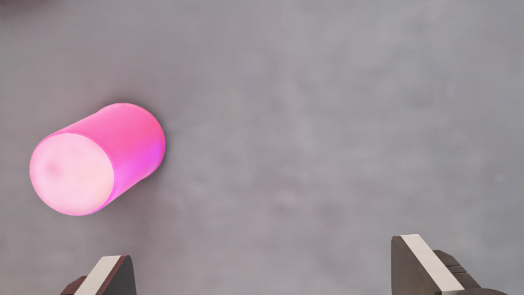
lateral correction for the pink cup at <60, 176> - left
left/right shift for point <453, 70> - right: 7.7 cm
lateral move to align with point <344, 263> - right: 3.5 cm
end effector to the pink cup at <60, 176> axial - 2.8 cm
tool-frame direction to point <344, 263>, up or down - down
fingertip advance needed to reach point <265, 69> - 7.7 cm
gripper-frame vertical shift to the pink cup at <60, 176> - up: 2.3 cm
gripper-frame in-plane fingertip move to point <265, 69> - right: 0.2 cm, then up: 5.4 cm
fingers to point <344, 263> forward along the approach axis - 7.5 cm
